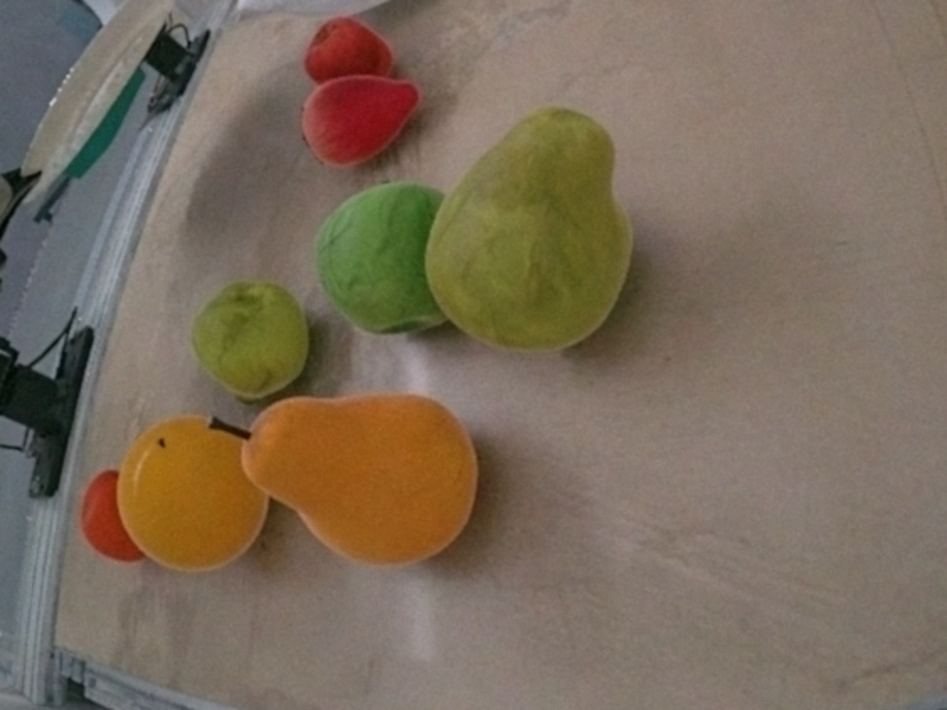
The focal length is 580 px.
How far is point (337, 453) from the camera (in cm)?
17.5
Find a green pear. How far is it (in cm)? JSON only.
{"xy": [535, 264], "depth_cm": 17.7}
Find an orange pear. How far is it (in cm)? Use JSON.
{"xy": [380, 498], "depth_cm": 17.7}
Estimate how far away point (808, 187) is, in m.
0.182
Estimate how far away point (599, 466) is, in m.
0.190
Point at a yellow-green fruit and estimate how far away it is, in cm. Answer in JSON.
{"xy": [243, 327], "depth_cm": 28.4}
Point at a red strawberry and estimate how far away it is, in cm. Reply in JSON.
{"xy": [347, 118], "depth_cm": 33.6}
